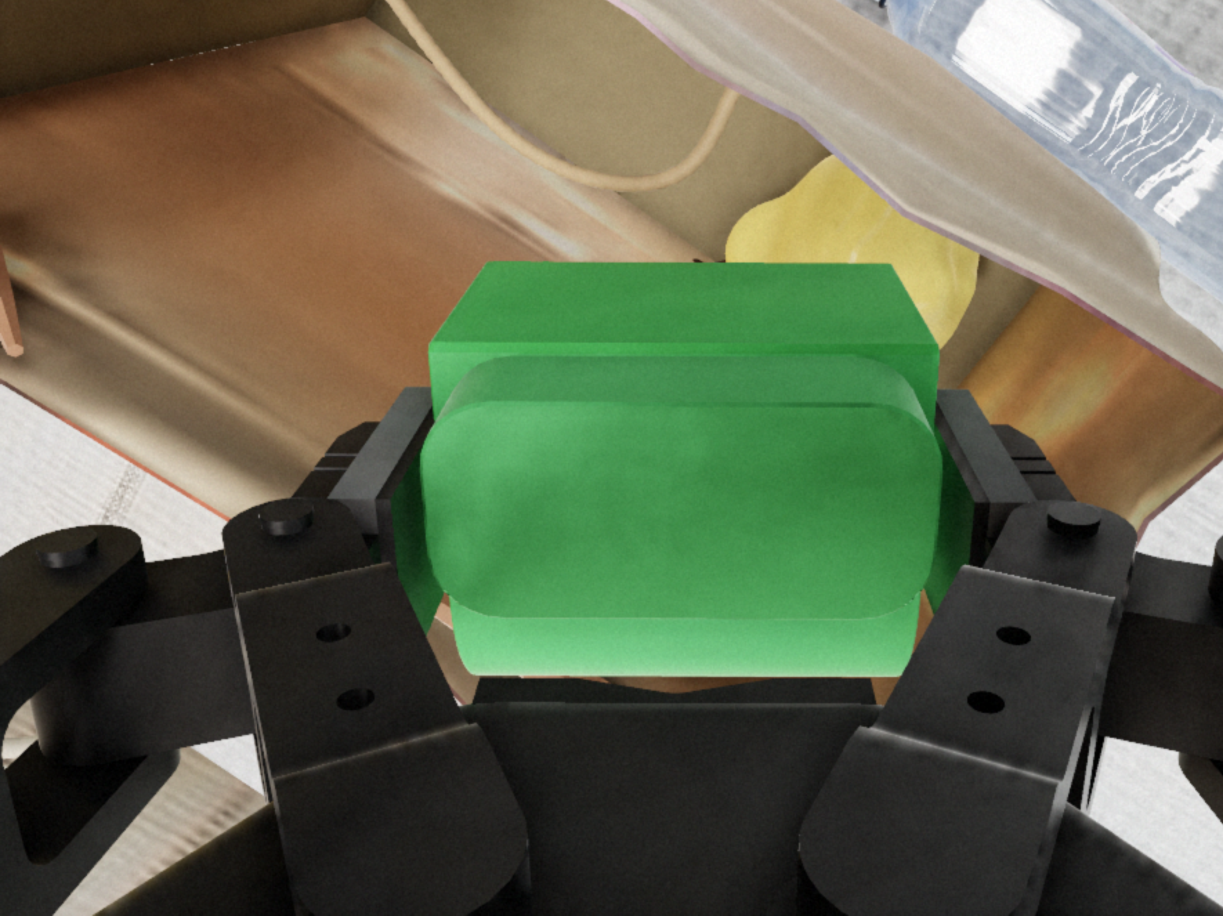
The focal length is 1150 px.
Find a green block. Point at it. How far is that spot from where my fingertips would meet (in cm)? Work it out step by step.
Where the fingertips would meet: pixel (686, 459), depth: about 15.6 cm
Green block: pixel (556, 466), depth: about 12.5 cm
Forward = object depth - fingertip depth = 12.5 - 15.6 = -3.1 cm
Right of the fingertips: about -1.4 cm
Down from the fingertips: about -0.1 cm
Total distance = sqrt(forward^2 + right^2 + down^2) = sqrt((-3.1)^2 + (-1.4)^2 + (-0.1)^2) = 3.4 cm
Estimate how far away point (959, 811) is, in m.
0.064
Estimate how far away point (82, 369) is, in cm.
23.3
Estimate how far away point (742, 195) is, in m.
0.461
